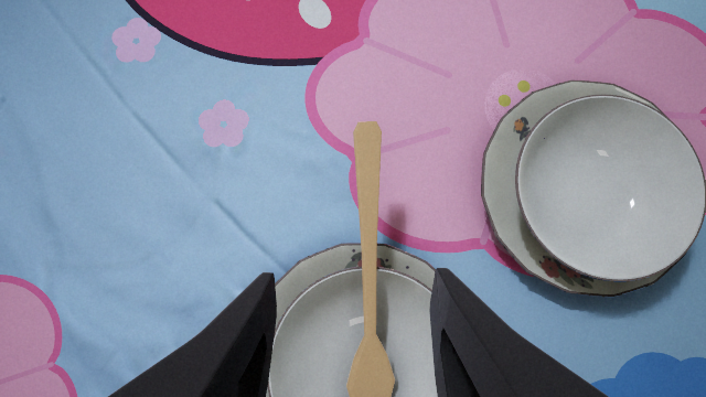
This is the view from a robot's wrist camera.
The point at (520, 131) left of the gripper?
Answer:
nope
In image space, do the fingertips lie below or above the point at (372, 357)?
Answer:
In the image, the fingertips are above the point at (372, 357).
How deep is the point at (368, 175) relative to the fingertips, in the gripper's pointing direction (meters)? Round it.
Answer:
Around 0.09 m to go.
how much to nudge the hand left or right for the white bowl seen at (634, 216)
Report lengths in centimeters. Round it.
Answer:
I'd say 15 cm right.
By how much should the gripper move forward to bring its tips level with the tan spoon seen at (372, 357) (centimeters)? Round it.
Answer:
Roughly 6 cm.
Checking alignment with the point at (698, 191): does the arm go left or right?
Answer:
From what I can see, right.
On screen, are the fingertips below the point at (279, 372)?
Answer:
Nope.
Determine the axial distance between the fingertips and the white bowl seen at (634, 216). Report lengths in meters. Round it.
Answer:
Around 0.11 m forward.
